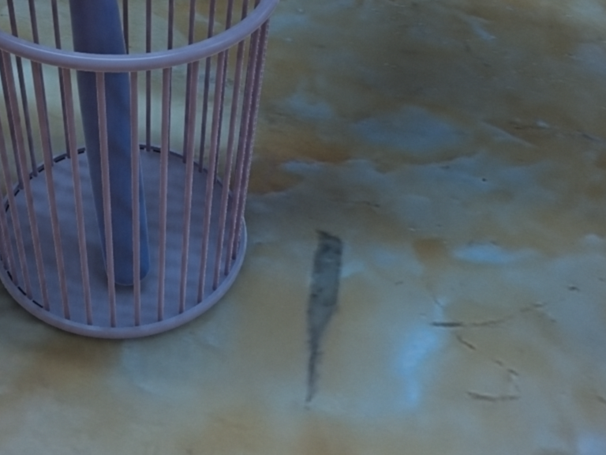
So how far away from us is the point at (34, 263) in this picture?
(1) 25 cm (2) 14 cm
1

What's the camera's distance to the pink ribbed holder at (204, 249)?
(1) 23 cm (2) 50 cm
1

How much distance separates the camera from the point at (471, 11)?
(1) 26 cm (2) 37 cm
2

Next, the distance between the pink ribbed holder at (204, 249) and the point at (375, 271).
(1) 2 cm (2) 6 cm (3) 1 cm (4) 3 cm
2

